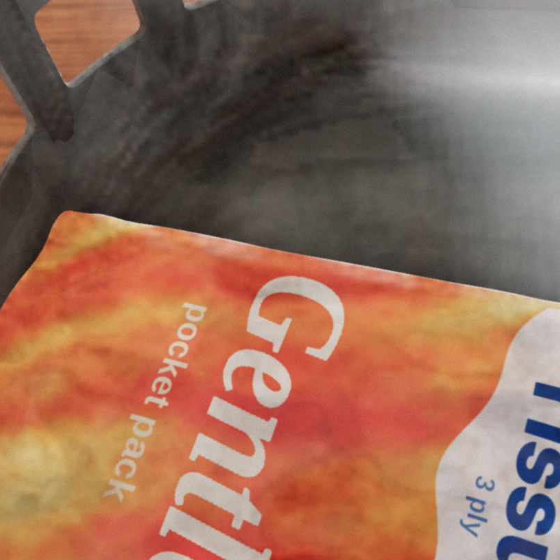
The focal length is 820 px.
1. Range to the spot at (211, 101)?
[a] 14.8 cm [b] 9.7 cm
[a] 14.8 cm
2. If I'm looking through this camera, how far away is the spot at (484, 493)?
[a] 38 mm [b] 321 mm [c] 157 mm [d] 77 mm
[d] 77 mm
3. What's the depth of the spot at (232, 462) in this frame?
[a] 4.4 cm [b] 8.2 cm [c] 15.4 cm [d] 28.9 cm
[b] 8.2 cm
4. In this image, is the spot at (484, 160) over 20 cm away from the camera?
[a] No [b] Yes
[a] No
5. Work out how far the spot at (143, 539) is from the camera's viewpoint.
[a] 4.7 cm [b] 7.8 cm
[b] 7.8 cm
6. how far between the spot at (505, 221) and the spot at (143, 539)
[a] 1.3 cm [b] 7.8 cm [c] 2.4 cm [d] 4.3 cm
[b] 7.8 cm
